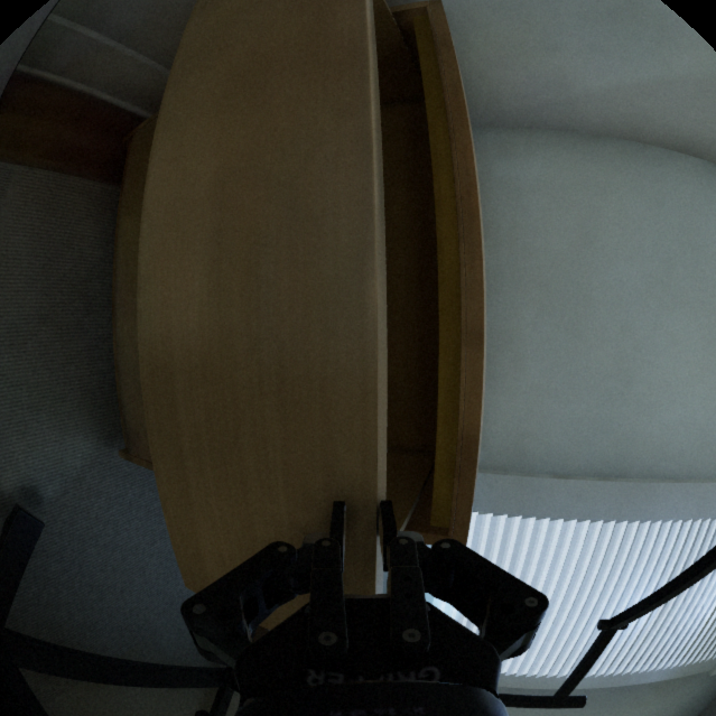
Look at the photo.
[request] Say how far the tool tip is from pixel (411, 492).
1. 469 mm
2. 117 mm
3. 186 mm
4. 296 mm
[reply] 4. 296 mm
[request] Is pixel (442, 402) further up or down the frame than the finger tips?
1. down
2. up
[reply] 2. up
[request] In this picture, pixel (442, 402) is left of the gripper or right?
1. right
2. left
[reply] 1. right
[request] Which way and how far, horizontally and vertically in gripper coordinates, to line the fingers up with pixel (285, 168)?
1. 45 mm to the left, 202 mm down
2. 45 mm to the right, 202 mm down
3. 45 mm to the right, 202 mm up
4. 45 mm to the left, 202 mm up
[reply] 4. 45 mm to the left, 202 mm up
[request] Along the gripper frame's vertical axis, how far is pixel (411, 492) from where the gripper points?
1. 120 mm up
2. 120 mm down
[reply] 2. 120 mm down
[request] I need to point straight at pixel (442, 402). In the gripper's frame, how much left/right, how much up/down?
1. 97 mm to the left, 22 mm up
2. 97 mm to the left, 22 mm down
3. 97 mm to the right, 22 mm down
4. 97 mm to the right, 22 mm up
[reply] 4. 97 mm to the right, 22 mm up
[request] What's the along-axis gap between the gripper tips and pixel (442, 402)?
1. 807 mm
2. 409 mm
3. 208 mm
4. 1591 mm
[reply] 3. 208 mm
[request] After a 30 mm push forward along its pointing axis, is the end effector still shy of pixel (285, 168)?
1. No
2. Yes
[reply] 1. No
